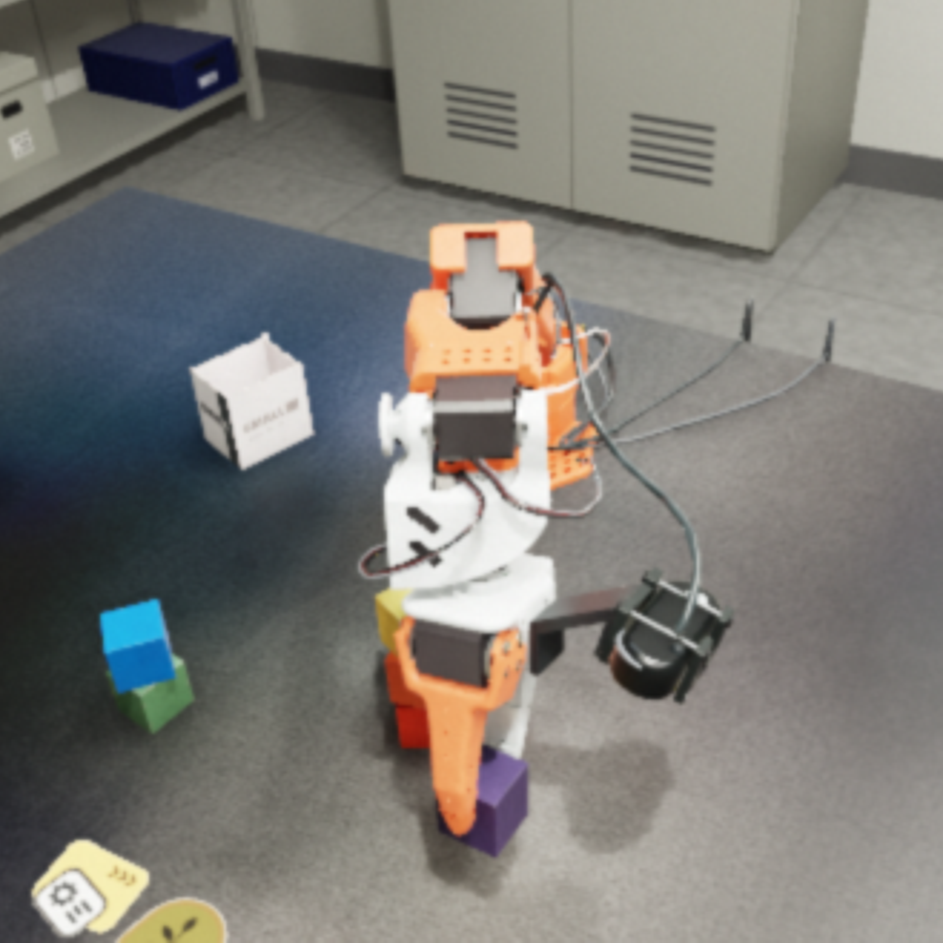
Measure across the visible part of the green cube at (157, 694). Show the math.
Physical size ≈ 3.7 cm
Edges: (118, 705), (188, 686)
Apparent size = √((188 − 118)² + (705 − 686)²) = 73 px
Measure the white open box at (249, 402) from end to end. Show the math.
Physical size ≈ 7.7 cm
Edges: (203, 425), (303, 377)
Apparent size = √((303 − 203)² + (425 − 377)²) = 111 px
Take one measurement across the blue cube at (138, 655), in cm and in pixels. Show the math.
Physical size ≈ 4.0 cm
Edges: (126, 608), (147, 685)
Apparent size = √((147 − 126)² + (685 − 608)²) = 80 px
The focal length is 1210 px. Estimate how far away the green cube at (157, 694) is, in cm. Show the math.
Distance from the camera = focal length × physical size / apparent size = 1210 × 3.7 / 73 = 61.3 cm
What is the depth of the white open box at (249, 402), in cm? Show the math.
Distance from the camera = focal length × physical size / apparent size = 1210 × 7.7 / 111 = 83.9 cm
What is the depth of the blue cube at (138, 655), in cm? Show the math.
Distance from the camera = focal length × physical size / apparent size = 1210 × 4.0 / 80 = 60.5 cm
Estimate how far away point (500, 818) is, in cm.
49.1
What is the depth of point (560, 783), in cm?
58.3
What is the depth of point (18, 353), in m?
0.95
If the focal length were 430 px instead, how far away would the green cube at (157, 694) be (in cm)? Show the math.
Distance from the camera = focal length × physical size / apparent size = 430 × 3.7 / 73 = 21.8 cm
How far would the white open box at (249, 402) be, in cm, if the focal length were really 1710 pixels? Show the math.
Distance from the camera = focal length × physical size / apparent size = 1710 × 7.7 / 111 = 118.6 cm
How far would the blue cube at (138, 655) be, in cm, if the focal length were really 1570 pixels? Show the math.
Distance from the camera = focal length × physical size / apparent size = 1570 × 4.0 / 80 = 78.5 cm
